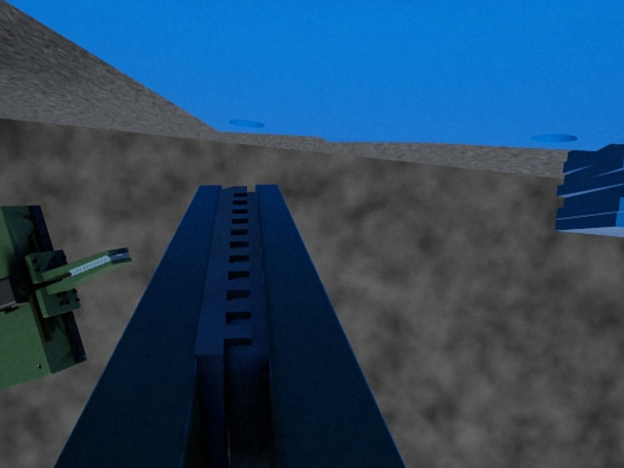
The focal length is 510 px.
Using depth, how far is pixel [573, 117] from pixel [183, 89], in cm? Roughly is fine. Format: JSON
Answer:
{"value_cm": 33}
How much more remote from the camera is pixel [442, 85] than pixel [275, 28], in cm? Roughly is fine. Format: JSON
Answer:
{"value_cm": 8}
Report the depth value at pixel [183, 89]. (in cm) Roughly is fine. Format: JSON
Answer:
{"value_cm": 45}
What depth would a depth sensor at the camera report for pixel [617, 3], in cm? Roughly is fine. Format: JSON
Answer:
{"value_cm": 24}
